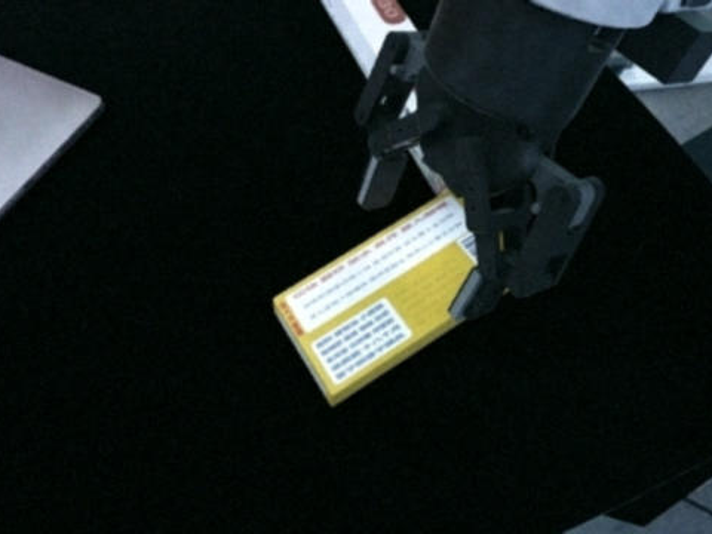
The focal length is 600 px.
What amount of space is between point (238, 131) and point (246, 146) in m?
0.02

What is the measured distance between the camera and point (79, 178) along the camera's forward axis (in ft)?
1.49

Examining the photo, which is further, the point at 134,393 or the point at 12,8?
the point at 12,8

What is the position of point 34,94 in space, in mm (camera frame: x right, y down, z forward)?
(-258, -139, 487)

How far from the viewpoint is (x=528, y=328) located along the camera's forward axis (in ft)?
1.16

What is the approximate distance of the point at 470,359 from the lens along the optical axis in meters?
0.35

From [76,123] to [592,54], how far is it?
1.280 ft

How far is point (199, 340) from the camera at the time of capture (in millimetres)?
374

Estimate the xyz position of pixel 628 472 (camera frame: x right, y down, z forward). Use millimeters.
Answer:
(142, 107, 308)

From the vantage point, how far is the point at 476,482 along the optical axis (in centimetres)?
31.3

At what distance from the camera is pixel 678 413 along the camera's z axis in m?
0.32

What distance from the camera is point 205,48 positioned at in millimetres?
513

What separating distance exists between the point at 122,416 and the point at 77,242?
0.452 ft

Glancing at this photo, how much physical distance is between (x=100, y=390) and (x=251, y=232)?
5.39 inches

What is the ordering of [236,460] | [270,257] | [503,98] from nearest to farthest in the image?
[503,98] < [236,460] < [270,257]

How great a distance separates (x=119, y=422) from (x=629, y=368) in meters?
0.30

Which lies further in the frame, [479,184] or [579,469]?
[579,469]

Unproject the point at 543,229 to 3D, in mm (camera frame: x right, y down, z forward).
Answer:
(80, -16, 254)

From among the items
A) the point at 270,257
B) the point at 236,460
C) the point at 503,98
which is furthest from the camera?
the point at 270,257

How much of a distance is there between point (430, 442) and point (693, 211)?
0.23 m

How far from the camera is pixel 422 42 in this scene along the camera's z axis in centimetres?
30.7

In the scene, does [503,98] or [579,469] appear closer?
[503,98]

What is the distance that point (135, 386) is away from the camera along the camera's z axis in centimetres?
36.3
